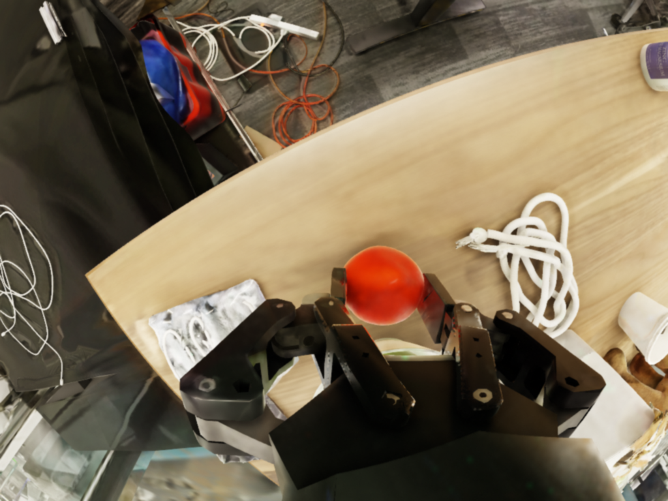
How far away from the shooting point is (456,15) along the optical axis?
0.931 m

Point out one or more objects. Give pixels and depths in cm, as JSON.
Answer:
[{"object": "white string", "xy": [61, 383], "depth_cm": 58.2}, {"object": "white cup", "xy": [635, 316], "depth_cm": 21.5}, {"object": "power strip", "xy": [284, 25], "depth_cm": 98.1}, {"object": "white rope", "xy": [548, 265], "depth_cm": 20.5}, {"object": "round red toy", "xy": [397, 291], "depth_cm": 14.1}]

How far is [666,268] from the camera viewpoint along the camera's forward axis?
0.725ft

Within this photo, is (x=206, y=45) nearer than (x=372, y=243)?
No

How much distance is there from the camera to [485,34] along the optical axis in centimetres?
99.5

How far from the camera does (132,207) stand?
413 mm

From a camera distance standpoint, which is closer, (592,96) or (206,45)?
(592,96)

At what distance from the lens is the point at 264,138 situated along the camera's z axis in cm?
118.3

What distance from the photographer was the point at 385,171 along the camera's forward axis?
0.200 metres

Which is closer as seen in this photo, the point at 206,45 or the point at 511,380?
the point at 511,380

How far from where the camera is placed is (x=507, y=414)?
2.77 inches

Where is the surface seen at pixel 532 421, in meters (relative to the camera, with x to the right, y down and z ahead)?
(0.056, 0.048, 0.067)

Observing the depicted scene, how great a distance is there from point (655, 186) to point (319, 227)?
1.093 ft

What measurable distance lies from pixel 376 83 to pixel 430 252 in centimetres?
110.7

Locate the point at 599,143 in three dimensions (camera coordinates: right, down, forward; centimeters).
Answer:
(21.7, -8.8, 18.2)

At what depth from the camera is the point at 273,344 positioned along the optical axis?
0.390ft

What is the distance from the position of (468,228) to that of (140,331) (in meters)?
0.301

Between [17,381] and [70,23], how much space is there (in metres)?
1.157
